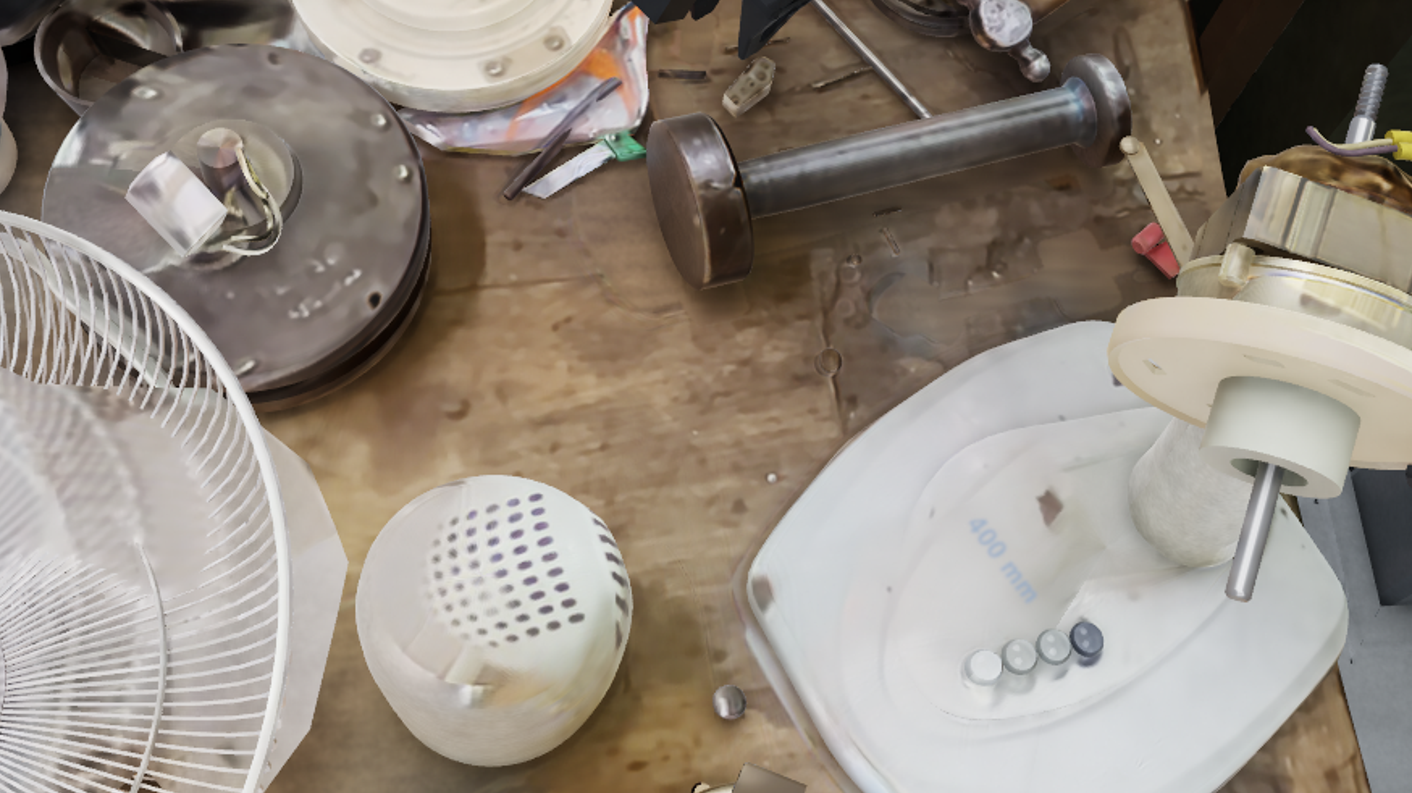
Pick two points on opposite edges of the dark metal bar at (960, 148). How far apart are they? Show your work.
Physical size ≈ 25.2 cm
Edges: (656, 209), (1132, 114)
Size in the image = √((1132 - 656)² + (209 - 114)²) = 485 px
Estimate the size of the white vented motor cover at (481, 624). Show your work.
Physical size ≈ 10.7 cm
Edges: (374, 678), (620, 555)
Size in the image = √((620 - 374)² + (678 - 555)²) = 275 px
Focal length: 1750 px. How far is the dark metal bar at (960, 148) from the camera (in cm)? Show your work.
Depth = focal length × physical size / size in the image = 1750 × 25.2 / 485 = 90.9 cm
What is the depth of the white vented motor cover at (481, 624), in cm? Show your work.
Depth = focal length × physical size / size in the image = 1750 × 10.7 / 275 = 68.1 cm
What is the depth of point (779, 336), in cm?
89.3
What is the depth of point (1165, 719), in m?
0.797
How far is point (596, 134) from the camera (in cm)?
91.8
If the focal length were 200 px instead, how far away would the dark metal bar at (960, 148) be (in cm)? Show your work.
Depth = focal length × physical size / size in the image = 200 × 25.2 / 485 = 10.4 cm
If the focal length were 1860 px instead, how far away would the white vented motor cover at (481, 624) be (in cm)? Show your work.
Depth = focal length × physical size / size in the image = 1860 × 10.7 / 275 = 72.4 cm
